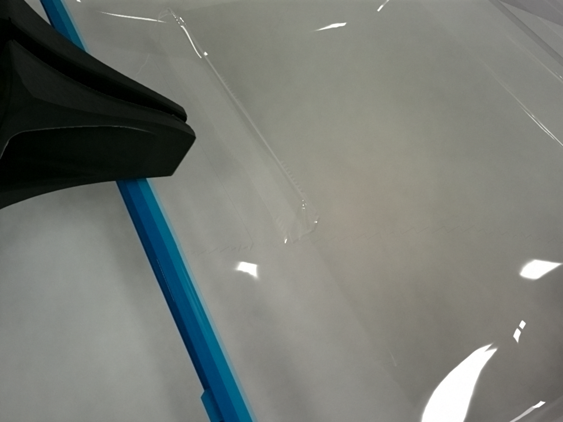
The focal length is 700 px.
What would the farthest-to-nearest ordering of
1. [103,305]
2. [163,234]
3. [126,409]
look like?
[103,305] → [126,409] → [163,234]

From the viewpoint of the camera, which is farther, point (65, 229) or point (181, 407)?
point (65, 229)

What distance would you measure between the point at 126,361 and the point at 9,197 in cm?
9.1

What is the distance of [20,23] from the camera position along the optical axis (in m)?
0.203

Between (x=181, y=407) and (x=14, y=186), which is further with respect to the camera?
(x=181, y=407)

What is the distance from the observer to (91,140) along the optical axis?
22.3cm

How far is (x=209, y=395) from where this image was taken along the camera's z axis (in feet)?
0.712

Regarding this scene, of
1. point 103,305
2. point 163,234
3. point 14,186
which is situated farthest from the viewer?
point 103,305

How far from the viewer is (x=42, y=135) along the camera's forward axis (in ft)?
0.706

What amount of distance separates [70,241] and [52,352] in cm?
5.4

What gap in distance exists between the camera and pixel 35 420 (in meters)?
0.257

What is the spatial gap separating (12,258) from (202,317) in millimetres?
120

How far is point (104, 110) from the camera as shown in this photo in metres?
0.212

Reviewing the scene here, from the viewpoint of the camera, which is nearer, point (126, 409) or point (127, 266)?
point (126, 409)

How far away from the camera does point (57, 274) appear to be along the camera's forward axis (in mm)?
296

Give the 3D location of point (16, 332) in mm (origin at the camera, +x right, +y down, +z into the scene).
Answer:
(-105, 48, 278)

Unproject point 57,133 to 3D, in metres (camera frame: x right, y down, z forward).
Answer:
(-0.069, -0.024, 0.217)

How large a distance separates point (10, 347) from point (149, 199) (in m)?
0.086

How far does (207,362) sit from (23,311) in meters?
0.107

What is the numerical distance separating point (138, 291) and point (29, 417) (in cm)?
6.5

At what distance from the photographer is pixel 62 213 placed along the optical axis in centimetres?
31.7

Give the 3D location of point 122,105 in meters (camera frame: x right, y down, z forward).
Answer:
(-0.050, -0.033, 0.220)

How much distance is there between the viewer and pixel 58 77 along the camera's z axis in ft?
0.669
